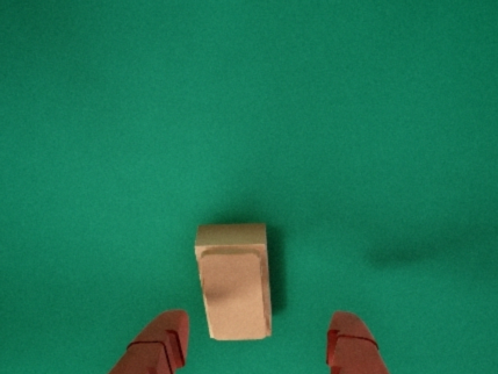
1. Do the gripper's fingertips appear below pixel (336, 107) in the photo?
yes
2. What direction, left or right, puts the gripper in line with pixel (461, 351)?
right
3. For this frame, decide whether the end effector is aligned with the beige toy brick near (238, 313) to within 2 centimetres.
yes
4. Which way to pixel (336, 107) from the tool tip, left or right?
right
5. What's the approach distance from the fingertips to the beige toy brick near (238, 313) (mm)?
7 millimetres
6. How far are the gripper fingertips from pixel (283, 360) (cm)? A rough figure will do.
4 centimetres
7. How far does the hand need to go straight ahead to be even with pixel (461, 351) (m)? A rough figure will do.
0.02 metres
